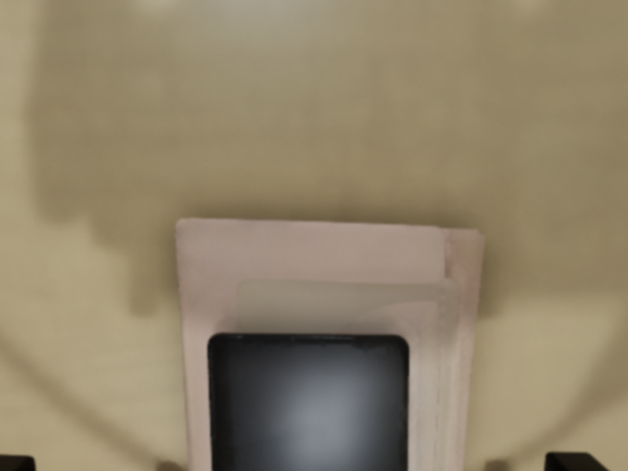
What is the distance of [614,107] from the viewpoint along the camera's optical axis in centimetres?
11.4

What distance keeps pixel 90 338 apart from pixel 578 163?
143mm

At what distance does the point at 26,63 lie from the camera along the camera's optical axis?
4.55 inches

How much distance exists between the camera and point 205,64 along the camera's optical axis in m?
0.115

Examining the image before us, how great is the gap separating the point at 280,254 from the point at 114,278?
0.049m

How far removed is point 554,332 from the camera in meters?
0.120

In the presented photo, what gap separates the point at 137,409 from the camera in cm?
12.4

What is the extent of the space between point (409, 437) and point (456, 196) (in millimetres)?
65

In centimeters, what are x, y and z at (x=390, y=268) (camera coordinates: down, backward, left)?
(0.8, -10.5, -1.9)

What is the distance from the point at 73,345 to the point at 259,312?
57 mm

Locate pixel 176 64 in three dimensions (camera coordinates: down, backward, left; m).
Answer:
(-0.045, -0.115, 0.036)

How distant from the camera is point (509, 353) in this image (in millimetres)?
120

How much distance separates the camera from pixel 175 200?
0.118m

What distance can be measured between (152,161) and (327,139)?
0.155 ft

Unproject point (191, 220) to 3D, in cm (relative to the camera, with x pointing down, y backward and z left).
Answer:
(-0.4, -11.0, 3.1)

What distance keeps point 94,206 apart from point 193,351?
4.8cm

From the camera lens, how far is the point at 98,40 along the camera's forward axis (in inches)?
4.52

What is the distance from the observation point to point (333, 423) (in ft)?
0.349
